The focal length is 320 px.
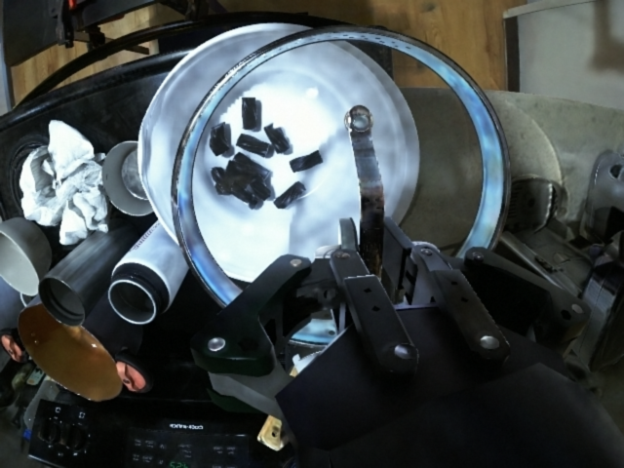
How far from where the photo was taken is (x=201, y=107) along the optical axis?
16.3cm

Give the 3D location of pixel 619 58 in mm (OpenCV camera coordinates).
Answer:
(952, -542, 562)

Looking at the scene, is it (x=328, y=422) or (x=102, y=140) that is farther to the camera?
(x=102, y=140)

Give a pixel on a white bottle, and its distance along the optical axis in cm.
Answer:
(152, 261), 29.3 cm

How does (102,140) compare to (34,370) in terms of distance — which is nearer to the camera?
(102,140)

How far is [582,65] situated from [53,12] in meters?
1.454

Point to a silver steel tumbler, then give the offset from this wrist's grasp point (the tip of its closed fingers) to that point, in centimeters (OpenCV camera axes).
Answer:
(68,300), offset (-36.7, 9.3, 18.4)

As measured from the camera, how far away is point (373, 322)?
8.3 cm

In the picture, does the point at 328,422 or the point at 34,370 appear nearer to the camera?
the point at 328,422

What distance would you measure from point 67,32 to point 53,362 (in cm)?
59.3

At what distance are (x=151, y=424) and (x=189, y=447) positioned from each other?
8.6 centimetres

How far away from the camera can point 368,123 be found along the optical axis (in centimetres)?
15.3

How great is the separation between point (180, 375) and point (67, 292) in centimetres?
31.3

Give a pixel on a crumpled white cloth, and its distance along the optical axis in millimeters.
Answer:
(60, 184), 382 millimeters

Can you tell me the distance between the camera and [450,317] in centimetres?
8.6

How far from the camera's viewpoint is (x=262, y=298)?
0.098 m

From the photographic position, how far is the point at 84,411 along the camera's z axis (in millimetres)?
451

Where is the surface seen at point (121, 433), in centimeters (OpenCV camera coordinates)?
(-34.0, 35.6, 42.8)

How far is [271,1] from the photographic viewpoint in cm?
105.1

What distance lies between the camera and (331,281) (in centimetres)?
12.1
